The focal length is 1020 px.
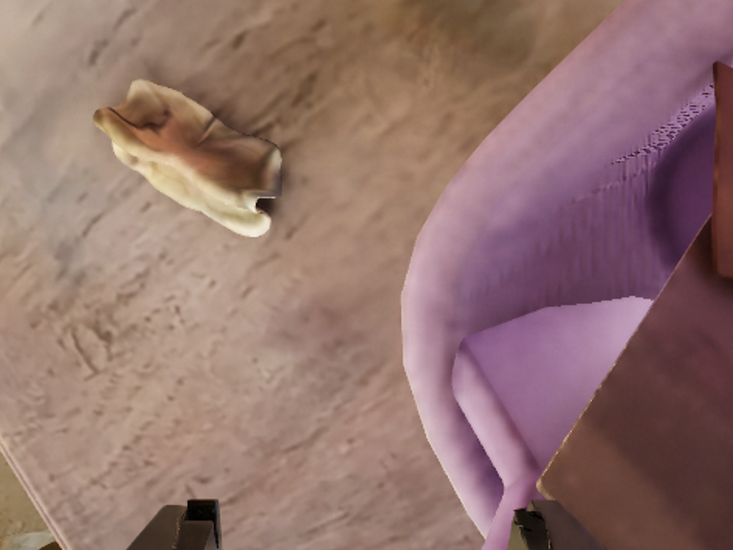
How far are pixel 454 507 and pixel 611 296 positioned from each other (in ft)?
0.43

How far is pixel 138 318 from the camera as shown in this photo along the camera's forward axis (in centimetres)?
39.7

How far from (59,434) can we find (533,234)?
28.3 centimetres

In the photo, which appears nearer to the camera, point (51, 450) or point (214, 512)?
point (214, 512)

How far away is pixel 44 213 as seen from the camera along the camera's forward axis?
0.40 meters

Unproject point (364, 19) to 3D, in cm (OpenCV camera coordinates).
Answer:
(-0.1, -8.4, 33.6)

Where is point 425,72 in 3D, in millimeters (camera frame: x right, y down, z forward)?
(19, -66, 332)

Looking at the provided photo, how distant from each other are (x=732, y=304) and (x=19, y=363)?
1.024 feet

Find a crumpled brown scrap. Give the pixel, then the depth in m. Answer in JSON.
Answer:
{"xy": [166, 134], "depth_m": 0.366}

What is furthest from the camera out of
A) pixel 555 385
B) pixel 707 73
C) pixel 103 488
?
pixel 103 488

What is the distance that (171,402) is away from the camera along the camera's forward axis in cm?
39.9

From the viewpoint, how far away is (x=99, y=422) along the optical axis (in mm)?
415

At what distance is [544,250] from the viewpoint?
218 millimetres

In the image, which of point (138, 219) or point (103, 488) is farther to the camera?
point (103, 488)

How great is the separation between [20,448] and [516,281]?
302 millimetres

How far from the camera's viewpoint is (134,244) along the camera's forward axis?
390mm

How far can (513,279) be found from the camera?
0.20 m

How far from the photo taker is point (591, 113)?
163 millimetres
